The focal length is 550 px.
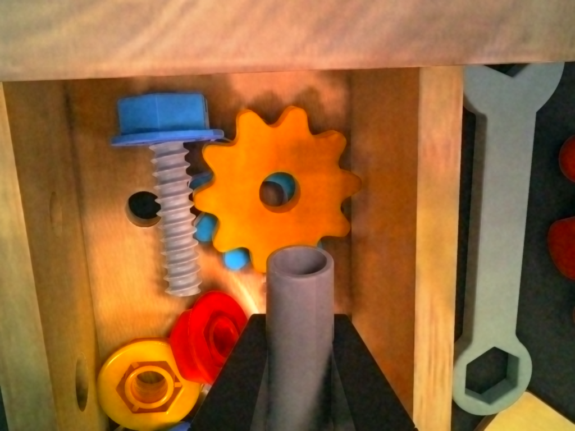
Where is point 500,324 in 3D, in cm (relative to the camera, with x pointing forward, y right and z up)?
(22.7, 8.8, -4.5)

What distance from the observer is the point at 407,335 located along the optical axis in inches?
6.06

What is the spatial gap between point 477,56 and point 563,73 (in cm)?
16.6

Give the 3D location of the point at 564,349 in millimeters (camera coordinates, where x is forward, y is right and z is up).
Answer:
(247, 124, -60)

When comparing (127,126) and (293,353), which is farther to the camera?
(127,126)

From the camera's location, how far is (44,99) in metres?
0.148

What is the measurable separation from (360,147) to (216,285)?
7.1cm

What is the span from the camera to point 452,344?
0.152 meters

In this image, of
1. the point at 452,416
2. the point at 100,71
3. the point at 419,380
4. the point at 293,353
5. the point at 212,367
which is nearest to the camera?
the point at 100,71

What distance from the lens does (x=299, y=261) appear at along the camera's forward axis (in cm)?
11.8

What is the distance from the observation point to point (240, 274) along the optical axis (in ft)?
0.652

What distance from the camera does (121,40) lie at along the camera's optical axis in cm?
6.6

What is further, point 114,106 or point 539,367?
point 539,367

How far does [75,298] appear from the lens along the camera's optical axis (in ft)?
0.546

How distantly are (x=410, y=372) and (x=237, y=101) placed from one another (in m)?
0.101

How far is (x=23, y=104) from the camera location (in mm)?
129

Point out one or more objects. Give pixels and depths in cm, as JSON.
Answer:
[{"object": "blue headed screw", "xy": [144, 127], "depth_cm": 15.4}, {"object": "grey wrench", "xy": [506, 138], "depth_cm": 20.7}]

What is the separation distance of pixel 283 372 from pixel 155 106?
81 millimetres
